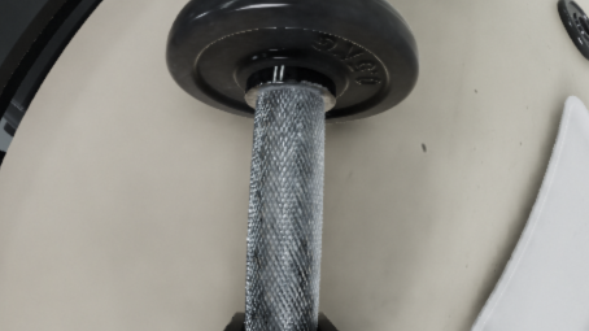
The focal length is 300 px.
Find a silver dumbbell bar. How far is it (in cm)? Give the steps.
Pixel: (274, 213)
Edges: (246, 263), (320, 263)
Span in the image = 320 - 246 = 74 px
Physical span ≈ 2.4 cm
Depth = focal length · physical span / span in the image = 300 · 2.4 / 74 = 9.7 cm
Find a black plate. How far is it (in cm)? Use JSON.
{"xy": [367, 59], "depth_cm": 8.7}
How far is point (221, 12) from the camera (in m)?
0.07
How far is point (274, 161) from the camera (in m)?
0.09
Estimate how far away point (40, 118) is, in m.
0.13
